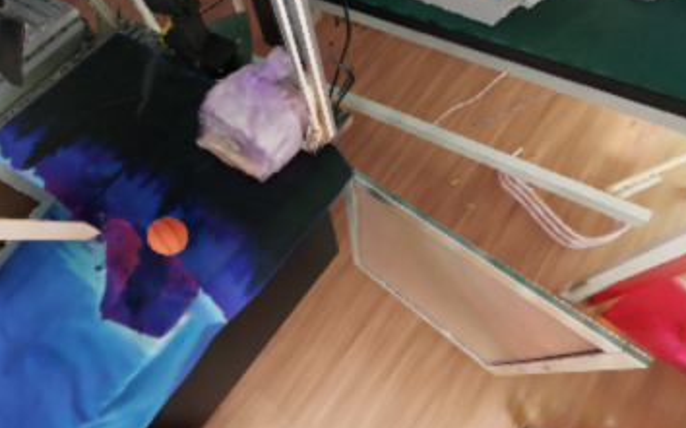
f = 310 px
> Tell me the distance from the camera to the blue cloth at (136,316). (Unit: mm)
439 mm.
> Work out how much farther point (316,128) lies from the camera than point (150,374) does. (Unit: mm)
by 150 mm
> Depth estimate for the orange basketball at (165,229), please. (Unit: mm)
That's 448 mm.
